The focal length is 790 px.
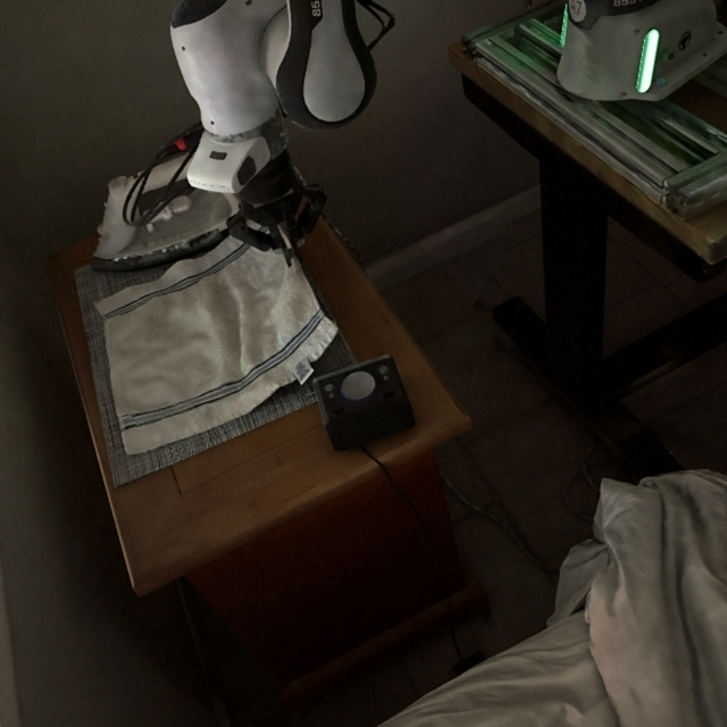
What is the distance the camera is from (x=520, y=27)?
3.868 ft

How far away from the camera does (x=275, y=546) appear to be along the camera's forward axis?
99.6cm

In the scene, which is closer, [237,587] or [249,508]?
[249,508]

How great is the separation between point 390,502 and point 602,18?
651 mm

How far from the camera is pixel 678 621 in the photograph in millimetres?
677

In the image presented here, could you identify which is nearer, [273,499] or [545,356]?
[273,499]

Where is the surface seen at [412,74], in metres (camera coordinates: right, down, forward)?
(0.104, -0.606, 1.648)

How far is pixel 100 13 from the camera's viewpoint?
52.26 inches

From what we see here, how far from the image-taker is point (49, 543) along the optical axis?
0.927 m

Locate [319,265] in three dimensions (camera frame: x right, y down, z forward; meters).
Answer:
(-0.063, -0.141, 1.131)

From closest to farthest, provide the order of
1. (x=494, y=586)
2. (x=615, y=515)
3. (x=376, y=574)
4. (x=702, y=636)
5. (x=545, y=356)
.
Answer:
(x=702, y=636)
(x=615, y=515)
(x=376, y=574)
(x=494, y=586)
(x=545, y=356)

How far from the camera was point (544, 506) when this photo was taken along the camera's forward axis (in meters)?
1.505

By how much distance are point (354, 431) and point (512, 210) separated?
1279 millimetres

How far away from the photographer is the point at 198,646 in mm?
1387

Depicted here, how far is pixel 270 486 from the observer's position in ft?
2.967

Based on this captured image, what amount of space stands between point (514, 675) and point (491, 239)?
1.432 m

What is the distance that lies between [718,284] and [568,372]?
0.550m
